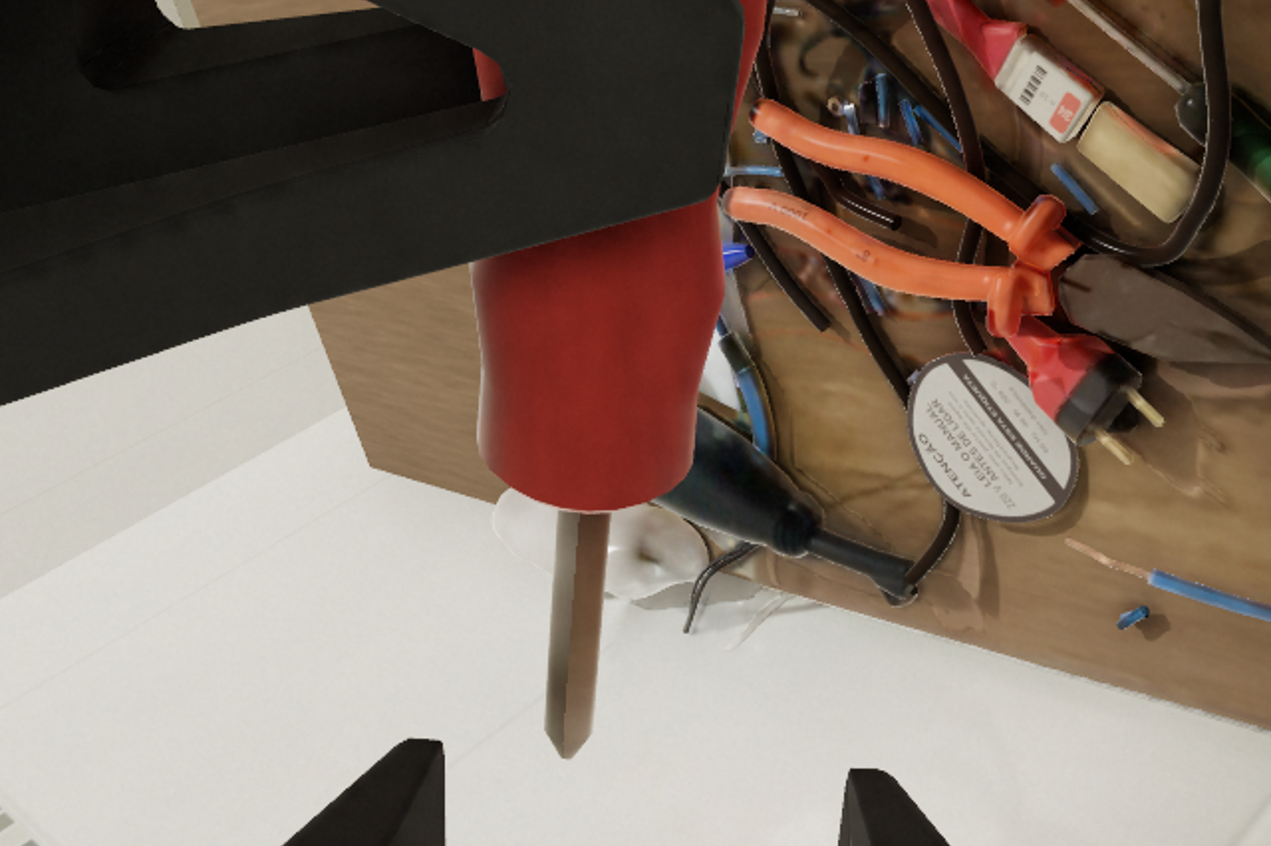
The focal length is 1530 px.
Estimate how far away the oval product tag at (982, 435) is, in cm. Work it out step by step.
Actual size ≈ 7.4 cm
Endpoints: (930, 361), (1040, 517)
Size in the image = √((1040 - 930)² + (517 - 361)²) = 191 px
Depth = focal length · actual size / size in the image = 1530 · 7.4 / 191 = 59.3 cm
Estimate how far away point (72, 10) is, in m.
0.13
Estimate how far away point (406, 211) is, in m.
0.10
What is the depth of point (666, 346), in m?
0.12
